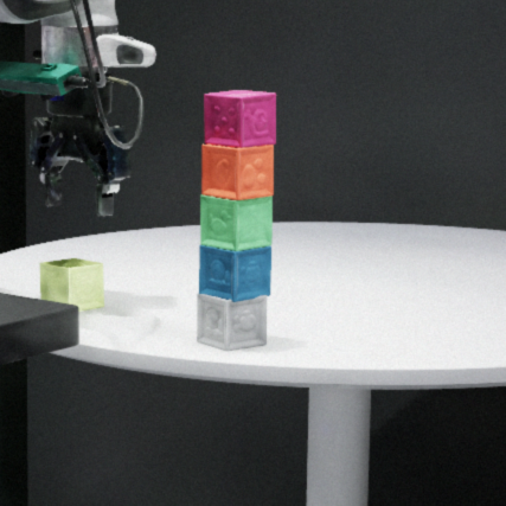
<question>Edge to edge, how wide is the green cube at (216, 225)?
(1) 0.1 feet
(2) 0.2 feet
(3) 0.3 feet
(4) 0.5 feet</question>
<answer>(2)</answer>
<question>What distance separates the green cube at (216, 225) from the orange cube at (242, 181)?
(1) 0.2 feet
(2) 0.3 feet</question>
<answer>(1)</answer>
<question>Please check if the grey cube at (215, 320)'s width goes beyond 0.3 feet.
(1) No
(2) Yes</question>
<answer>(1)</answer>
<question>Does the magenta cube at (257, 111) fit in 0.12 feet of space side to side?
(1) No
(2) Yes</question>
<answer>(1)</answer>
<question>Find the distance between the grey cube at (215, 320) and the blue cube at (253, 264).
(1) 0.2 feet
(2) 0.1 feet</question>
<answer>(1)</answer>
